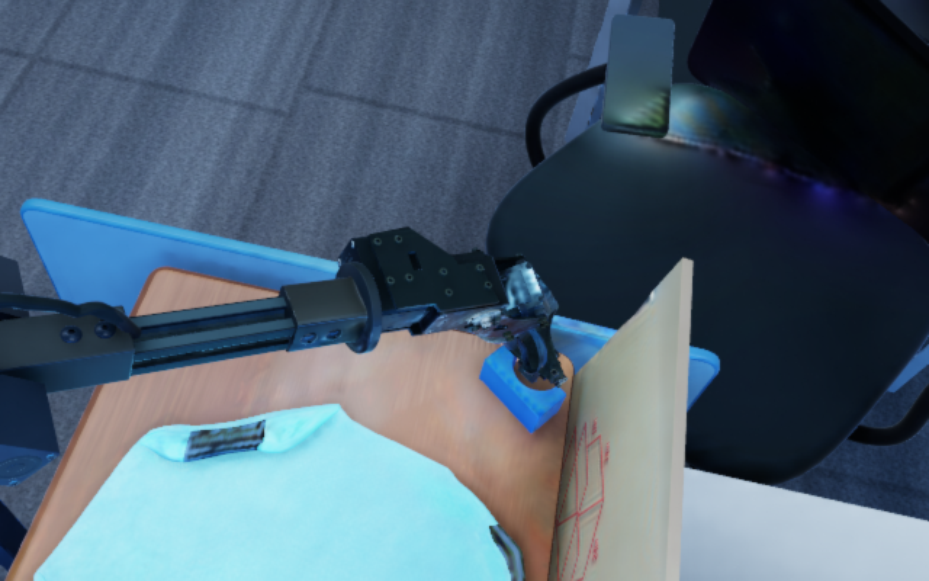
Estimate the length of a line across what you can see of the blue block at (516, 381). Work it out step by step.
Real span ≈ 6.3 cm
Edge pixels: (490, 355), (551, 416)
Span in the image = sqrt((551 - 490)^2 + (416 - 355)^2) = 86 px
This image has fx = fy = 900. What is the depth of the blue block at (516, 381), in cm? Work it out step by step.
Depth = focal length * real span / span in the image = 900 * 6.3 / 86 = 65.9 cm
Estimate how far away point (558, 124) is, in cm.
179.7
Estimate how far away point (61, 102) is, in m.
1.663
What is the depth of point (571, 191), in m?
1.127
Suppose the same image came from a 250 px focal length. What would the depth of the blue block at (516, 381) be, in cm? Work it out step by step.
Depth = focal length * real span / span in the image = 250 * 6.3 / 86 = 18.3 cm
